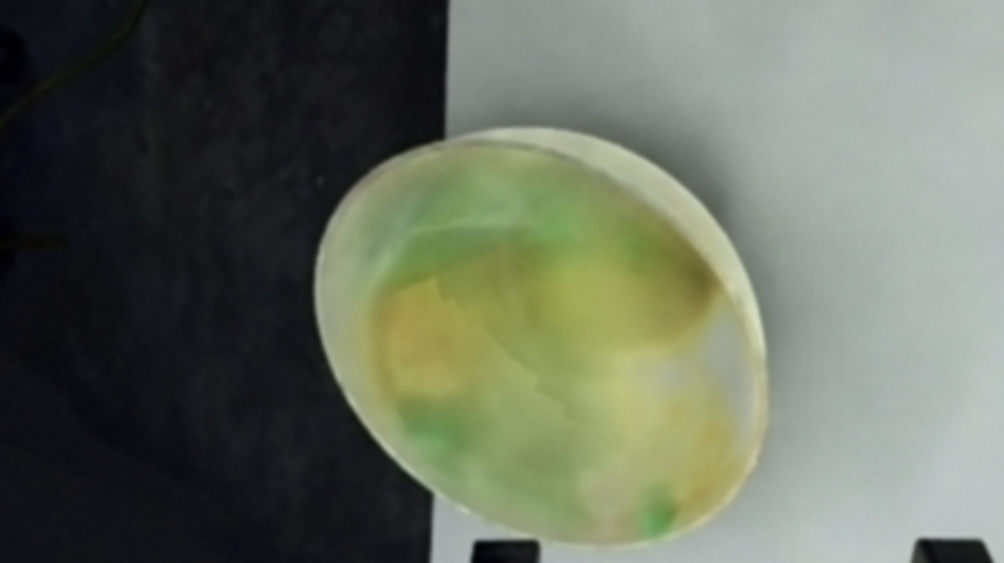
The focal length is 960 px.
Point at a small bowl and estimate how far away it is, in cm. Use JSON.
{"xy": [534, 332], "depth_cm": 20.1}
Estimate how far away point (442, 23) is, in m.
1.04
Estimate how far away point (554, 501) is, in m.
0.19
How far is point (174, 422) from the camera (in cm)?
158.2
